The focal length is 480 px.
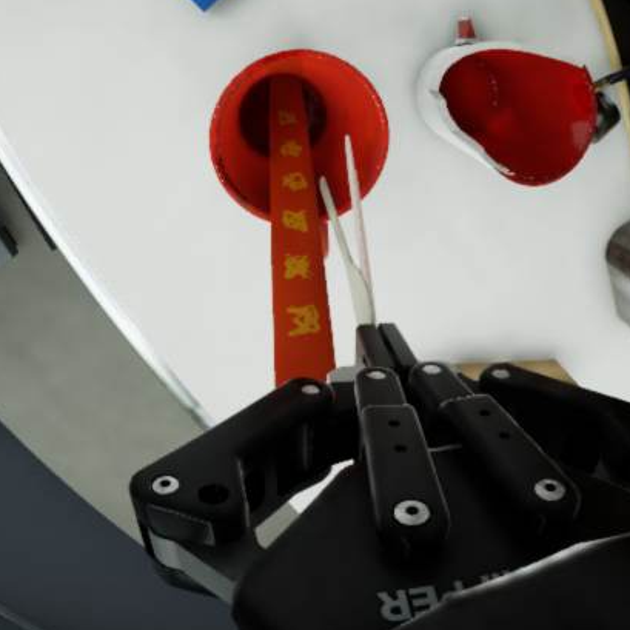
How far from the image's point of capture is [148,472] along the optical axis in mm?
87

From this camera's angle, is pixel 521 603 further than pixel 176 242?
No

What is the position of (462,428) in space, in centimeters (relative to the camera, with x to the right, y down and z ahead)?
(3.1, 2.5, 9.7)

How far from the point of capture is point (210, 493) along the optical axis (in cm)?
8.6

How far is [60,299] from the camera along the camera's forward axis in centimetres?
127.3

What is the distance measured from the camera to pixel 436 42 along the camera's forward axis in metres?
0.30

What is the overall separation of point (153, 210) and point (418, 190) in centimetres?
20.6

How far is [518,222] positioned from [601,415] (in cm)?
32.7

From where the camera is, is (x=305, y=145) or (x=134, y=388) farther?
(x=134, y=388)

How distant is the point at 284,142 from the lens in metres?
0.26

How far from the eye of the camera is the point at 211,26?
27.8cm

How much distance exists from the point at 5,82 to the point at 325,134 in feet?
0.80

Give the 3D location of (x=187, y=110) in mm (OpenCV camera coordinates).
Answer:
(-90, -142, 305)

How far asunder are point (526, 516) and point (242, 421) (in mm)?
63

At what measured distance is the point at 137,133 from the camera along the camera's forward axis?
307mm

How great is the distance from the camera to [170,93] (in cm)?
29.7

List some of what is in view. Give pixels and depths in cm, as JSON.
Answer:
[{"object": "white red lined cup", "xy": [539, 140], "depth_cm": 27.9}]

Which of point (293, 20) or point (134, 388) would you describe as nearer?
point (293, 20)
